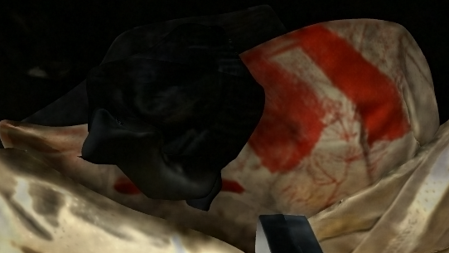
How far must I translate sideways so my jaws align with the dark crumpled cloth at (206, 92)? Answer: 0.7 inches to the left
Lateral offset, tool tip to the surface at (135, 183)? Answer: 2.0 inches to the left
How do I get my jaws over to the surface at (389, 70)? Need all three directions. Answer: 3.1 inches to the right; 1.4 inches up; 5.1 inches forward
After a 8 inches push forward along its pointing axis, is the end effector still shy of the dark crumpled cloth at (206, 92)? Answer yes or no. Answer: no
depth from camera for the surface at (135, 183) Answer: 9.8 inches
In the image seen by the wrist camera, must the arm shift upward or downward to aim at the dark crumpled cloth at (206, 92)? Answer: up
